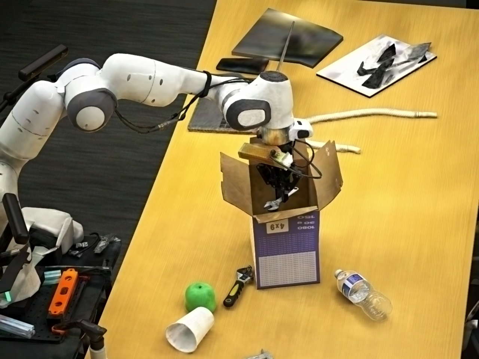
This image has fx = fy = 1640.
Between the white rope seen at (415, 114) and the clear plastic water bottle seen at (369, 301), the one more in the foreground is the clear plastic water bottle.
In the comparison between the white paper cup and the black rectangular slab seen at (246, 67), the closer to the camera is the white paper cup.
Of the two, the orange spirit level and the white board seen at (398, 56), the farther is the white board.
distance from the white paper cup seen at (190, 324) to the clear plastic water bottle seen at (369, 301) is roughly 0.5 m
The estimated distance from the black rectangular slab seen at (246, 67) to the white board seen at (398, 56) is 0.5 m.
